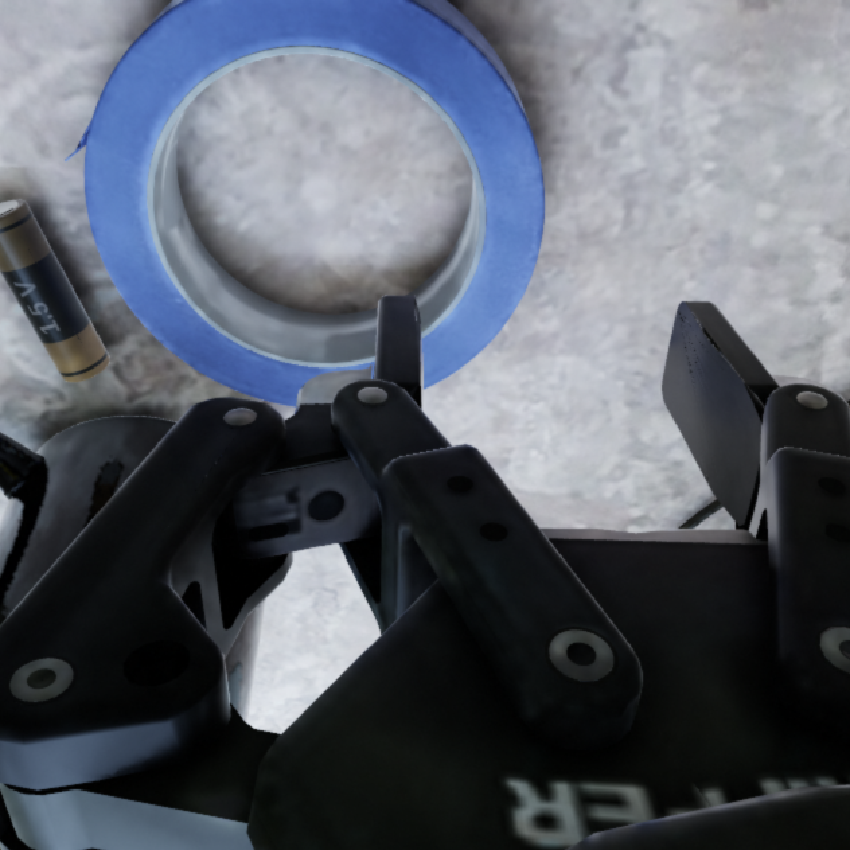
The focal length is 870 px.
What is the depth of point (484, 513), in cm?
9.5
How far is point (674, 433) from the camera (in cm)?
28.3
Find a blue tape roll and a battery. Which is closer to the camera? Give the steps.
Blue tape roll: pixel (159, 242), depth ~ 20.9 cm
Battery: pixel (69, 340), depth ~ 23.7 cm
Comparison: 20.9 < 23.7
Closer: blue tape roll
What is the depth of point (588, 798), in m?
0.073
